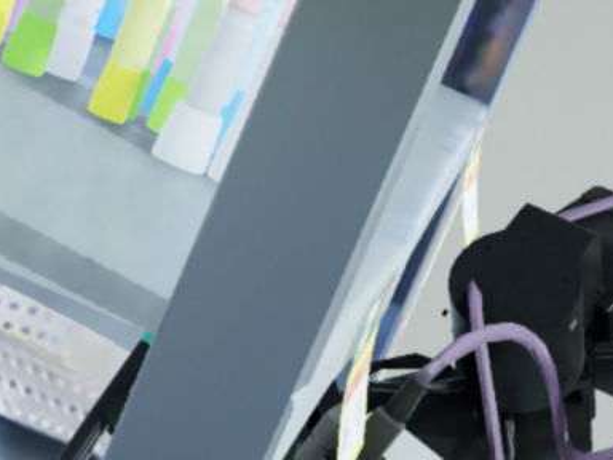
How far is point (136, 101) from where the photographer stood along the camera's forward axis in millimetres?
1064

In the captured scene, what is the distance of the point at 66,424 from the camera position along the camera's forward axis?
81.52 inches

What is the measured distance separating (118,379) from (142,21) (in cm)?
28.1

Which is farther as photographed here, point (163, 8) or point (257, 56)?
point (257, 56)

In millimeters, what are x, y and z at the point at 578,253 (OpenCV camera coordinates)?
(116, 10, 1201)

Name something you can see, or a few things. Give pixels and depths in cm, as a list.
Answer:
- yellow glue tube (136, 58): 103.8 cm
- white cylinder (214, 77): 99.7 cm
- green cylinder (31, 42): 106.9 cm

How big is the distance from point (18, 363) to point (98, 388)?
0.063 meters

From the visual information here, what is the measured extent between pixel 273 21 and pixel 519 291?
0.170 metres

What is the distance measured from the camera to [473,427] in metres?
1.243

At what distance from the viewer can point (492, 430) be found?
3.776 ft

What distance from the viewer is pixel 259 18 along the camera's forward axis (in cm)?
103.6

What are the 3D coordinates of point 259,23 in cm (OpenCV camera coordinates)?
(-1.7, -7.6, 103.7)

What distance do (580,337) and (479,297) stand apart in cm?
5.2

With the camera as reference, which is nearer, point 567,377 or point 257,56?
point 257,56

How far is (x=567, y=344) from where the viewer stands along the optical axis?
1198 mm

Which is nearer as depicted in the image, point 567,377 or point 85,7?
point 85,7

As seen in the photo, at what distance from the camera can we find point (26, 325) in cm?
225.2

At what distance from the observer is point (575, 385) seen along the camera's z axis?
123.0 centimetres
